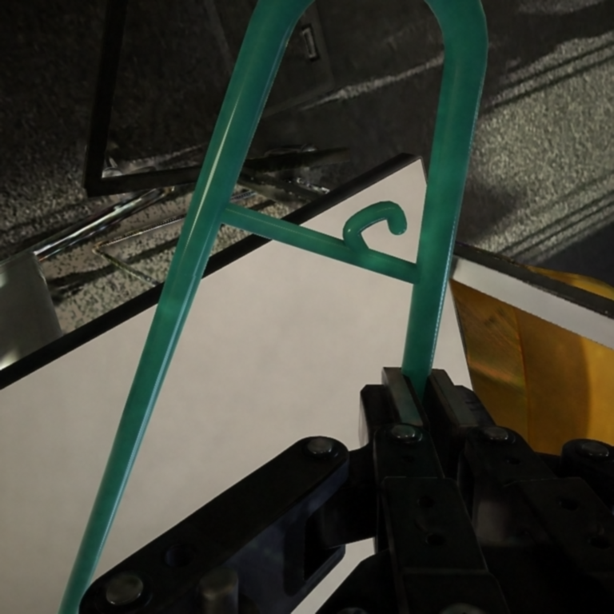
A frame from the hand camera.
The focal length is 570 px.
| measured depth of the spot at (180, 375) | 421 millimetres |
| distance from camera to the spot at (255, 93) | 108 millimetres |
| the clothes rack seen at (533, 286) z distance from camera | 436 millimetres |
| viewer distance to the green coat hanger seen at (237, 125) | 112 millimetres |
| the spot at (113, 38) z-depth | 838 millimetres |
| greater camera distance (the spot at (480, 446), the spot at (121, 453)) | the spot at (121, 453) |
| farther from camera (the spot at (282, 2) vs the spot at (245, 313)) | the spot at (245, 313) |
